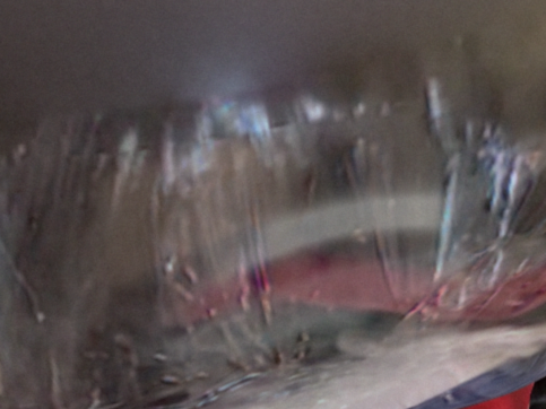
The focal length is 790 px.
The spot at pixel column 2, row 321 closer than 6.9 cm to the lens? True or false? False
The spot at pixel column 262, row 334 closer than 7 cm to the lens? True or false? False
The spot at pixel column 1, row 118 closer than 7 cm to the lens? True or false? False
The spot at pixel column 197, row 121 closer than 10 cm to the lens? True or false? False
